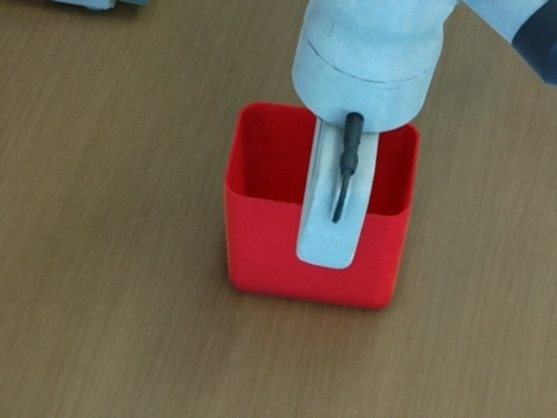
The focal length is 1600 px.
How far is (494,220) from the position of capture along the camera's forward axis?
50.45 inches

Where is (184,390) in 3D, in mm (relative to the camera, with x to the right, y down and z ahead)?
(-69, 133, 1172)

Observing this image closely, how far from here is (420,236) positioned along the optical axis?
1.269m

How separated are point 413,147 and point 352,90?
0.728 feet

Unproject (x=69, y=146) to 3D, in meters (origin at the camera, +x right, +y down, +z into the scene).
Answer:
(-0.172, -0.052, 1.317)

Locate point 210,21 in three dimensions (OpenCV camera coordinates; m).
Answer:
(-0.060, -0.166, 1.414)

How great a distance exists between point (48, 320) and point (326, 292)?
21.0cm

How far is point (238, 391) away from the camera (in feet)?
3.847

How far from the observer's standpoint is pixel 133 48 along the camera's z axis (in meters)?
1.390

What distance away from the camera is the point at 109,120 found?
1337 millimetres

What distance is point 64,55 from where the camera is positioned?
1382 mm

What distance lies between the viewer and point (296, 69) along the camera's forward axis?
1.016 metres

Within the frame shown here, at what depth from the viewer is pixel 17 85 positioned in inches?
53.48

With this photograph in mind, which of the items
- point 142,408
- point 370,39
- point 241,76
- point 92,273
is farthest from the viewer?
point 241,76

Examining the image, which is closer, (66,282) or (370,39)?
(370,39)

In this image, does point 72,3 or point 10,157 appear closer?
point 10,157

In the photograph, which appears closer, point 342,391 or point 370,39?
point 370,39

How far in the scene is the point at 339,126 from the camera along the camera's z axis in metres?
1.007

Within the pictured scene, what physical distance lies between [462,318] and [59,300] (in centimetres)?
30.8

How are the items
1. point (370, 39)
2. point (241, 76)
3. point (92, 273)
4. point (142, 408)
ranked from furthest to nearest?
point (241, 76) > point (92, 273) > point (142, 408) > point (370, 39)

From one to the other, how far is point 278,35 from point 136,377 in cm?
37.4

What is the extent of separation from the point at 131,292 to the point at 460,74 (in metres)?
0.360

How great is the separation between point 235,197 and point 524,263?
25.7cm
